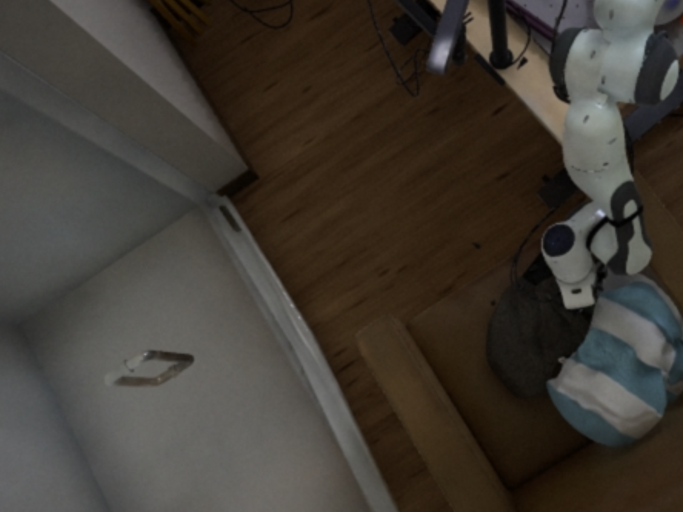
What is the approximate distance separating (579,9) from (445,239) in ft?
3.151

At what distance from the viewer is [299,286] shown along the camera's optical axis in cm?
256.3

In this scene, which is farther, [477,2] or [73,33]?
[477,2]

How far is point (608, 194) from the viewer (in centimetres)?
136.6

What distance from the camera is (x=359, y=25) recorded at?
2693mm

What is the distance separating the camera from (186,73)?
2.637 metres

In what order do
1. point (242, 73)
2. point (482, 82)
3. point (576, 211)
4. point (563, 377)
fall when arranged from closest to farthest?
point (576, 211) → point (563, 377) → point (482, 82) → point (242, 73)

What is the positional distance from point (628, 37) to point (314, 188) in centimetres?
150.4

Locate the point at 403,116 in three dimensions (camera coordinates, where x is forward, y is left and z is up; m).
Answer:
(2.591, -0.213, 0.474)

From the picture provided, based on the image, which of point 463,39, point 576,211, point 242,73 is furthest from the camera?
point 242,73

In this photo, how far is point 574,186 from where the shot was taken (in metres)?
2.320

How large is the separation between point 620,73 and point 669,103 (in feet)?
4.016

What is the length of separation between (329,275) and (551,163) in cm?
81.2

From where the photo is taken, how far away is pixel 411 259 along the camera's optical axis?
8.175 feet

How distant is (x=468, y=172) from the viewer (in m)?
2.502

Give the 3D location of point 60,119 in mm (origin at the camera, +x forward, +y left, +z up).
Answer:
(1896, 674, 330)

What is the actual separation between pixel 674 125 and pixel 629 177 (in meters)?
1.171

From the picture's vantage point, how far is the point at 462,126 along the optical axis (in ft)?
8.322

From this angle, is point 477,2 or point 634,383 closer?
point 634,383

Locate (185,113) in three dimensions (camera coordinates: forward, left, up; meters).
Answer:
(2.133, 0.425, 0.392)

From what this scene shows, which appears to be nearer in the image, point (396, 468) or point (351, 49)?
point (396, 468)

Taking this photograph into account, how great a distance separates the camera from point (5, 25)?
5.000 feet

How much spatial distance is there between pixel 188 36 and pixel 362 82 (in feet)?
2.125
